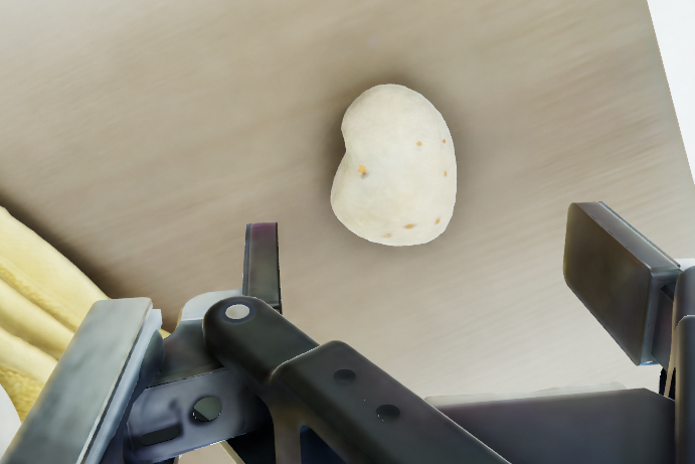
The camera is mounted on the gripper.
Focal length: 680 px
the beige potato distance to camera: 20.9 cm
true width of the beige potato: 3.7 cm
